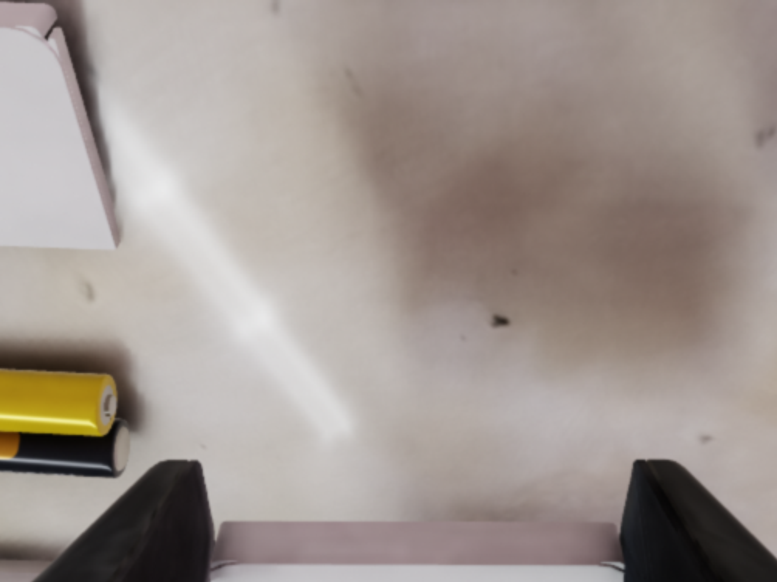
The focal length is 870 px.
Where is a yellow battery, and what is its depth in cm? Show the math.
Position in the image: (2, 397)
Edges: (21, 431), (24, 370)
Apparent size = sqrt((24 - 21)^2 + (431 - 370)^2) = 61 px
Real size: about 1.0 cm
Depth = focal length * real size / apparent size = 870 * 1.0 / 61 = 14.3 cm
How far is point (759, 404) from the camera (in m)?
0.153
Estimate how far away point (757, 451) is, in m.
0.161
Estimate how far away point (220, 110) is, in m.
0.121
